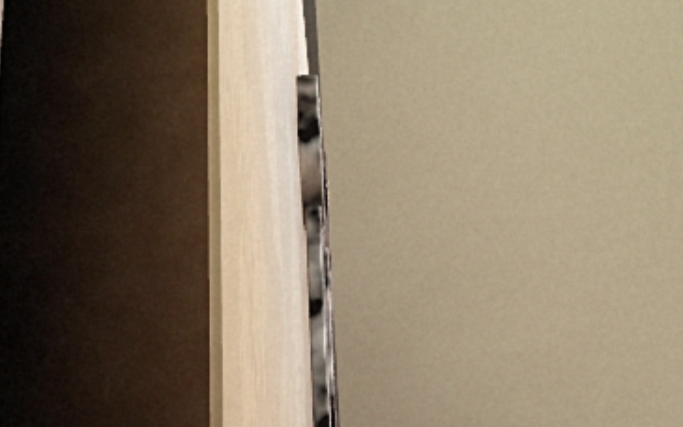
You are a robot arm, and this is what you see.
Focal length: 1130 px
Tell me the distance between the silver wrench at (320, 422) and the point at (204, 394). 19 centimeters
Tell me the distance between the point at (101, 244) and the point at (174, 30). 2 centimeters
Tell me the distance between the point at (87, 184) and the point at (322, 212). 21 centimeters
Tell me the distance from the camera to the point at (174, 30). 10 centimeters
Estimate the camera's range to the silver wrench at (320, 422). 28 centimeters
